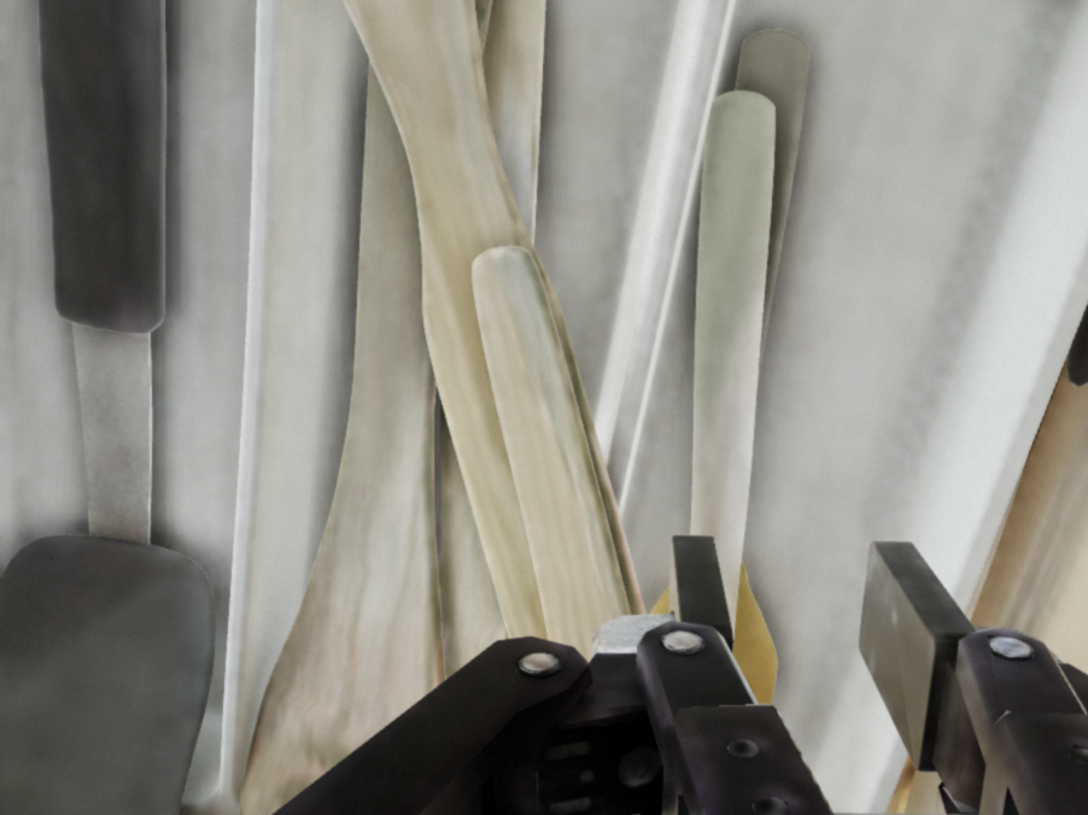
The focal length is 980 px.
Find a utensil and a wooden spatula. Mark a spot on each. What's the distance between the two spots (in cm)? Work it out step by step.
Utensil: at (740, 123), depth ≈ 24.3 cm
Wooden spatula: at (568, 599), depth ≈ 24.8 cm
Offset in the image plane ≈ 12.6 cm
Depth offset = 24.8 - 24.3 = 0.5 cm
Total distance = √(offset in the image plane² + depth offset²) = √(12.6² + 0.5²) = 12.6 cm
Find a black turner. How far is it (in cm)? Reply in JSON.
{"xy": [75, 605], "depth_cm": 28.9}
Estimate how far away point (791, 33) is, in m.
0.242
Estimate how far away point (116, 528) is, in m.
0.294
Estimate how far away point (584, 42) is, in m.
0.247
